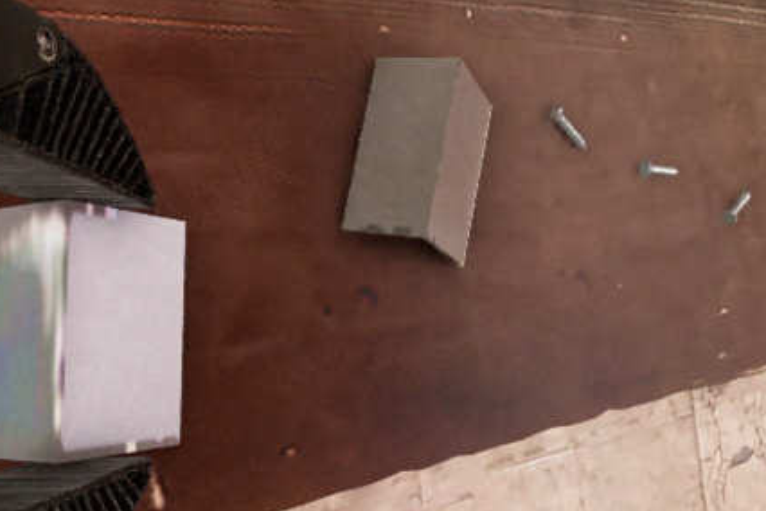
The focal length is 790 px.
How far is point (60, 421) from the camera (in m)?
0.169
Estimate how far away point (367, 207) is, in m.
0.243
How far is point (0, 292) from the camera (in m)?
0.179
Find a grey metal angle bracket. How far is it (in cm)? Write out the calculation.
Location: (437, 137)
Endpoints: (405, 235), (440, 57)
Size in the image = sqrt((440 - 405)^2 + (235 - 57)^2) = 181 px
Real size ≈ 5.8 cm
Depth = focal length * real size / size in the image = 790 * 5.8 / 181 = 25.3 cm
